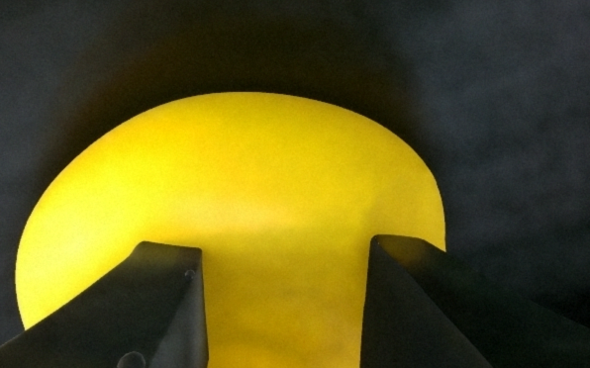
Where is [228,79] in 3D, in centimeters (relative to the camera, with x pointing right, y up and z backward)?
(-0.7, 1.1, -8.7)

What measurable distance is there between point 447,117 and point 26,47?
4.5 cm

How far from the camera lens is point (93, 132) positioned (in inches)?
3.54

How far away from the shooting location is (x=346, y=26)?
0.08 m

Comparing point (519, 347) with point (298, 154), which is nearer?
point (519, 347)

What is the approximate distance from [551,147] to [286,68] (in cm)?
3.1

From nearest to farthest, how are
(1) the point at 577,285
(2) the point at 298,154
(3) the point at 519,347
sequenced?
(3) the point at 519,347
(2) the point at 298,154
(1) the point at 577,285

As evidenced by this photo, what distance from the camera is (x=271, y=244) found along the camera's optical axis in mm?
71

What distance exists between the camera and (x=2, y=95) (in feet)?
0.28

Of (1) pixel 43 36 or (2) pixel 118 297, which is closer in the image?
(2) pixel 118 297

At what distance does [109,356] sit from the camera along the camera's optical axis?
0.153ft

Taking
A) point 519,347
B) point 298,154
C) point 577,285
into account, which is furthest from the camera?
point 577,285

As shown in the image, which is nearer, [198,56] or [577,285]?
[198,56]

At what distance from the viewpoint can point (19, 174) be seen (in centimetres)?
9.3

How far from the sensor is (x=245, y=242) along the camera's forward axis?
7.1 cm

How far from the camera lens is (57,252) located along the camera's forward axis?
0.08 meters

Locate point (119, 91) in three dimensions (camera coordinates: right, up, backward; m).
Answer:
(-0.019, 0.010, -0.087)

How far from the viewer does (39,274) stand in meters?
0.08

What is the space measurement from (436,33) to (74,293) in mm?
45

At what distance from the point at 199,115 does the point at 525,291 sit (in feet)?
0.18

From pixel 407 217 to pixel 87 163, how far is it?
0.104 feet

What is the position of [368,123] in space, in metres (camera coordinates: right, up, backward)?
(0.007, 0.006, -0.082)

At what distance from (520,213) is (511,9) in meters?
0.03
